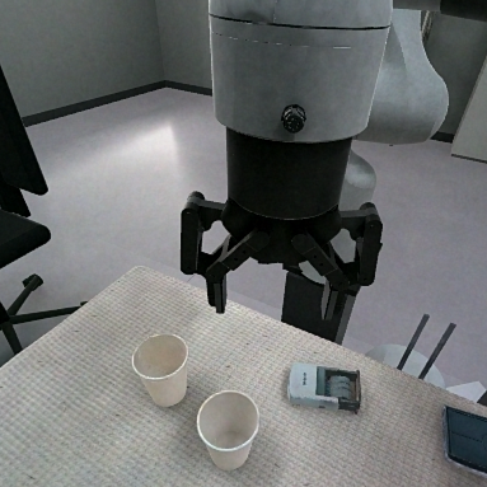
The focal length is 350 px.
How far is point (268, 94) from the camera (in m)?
0.15
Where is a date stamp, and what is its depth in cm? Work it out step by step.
Position in the image: (335, 384)
Edge pixels: (322, 409), (327, 365)
Span in the image = √((327 − 322)² + (409 − 365)²) = 44 px
Real span ≈ 6.7 cm
Depth = focal length × real span / span in the image = 350 × 6.7 / 44 = 53.3 cm
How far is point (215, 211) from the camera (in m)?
0.24
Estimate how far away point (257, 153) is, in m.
0.18
